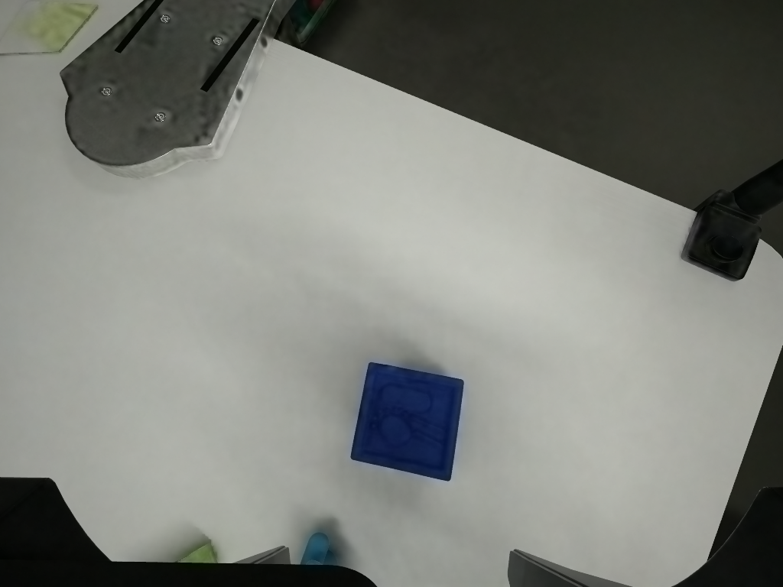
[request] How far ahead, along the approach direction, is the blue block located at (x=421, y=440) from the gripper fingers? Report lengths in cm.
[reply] roughly 8.1cm
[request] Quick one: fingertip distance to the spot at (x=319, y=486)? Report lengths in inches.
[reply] roughly 7.7in
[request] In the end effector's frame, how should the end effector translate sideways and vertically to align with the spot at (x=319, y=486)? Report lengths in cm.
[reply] left by 6.1cm, down by 10.9cm
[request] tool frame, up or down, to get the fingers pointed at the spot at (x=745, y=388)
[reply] down
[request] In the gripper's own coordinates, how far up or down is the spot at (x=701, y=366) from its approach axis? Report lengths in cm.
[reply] down by 2.2cm
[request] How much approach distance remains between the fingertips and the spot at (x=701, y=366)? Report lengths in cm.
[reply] roughly 18.6cm
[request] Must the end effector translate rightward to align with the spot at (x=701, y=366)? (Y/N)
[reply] Y
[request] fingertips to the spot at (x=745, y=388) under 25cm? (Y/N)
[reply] N
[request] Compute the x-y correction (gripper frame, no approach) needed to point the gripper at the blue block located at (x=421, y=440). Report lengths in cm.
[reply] right by 1.2cm, down by 1.3cm
